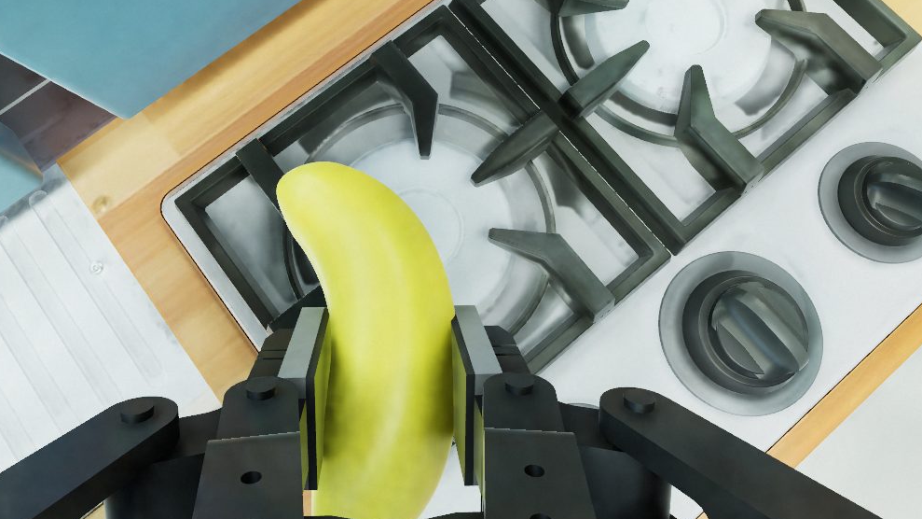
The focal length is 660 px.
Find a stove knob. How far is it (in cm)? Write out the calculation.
Pixel: (759, 343)
Opposite edges: (702, 373), (785, 290)
Size in the image = sqrt((785 - 702)^2 + (373 - 290)^2) = 117 px
True size ≈ 4.3 cm
Distance = focal length * true size / size in the image = 660 * 4.3 / 117 = 24.3 cm
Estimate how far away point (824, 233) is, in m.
0.258
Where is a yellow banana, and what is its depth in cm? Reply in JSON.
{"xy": [412, 308], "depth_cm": 13.3}
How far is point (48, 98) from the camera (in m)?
0.251
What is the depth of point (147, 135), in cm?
28.8
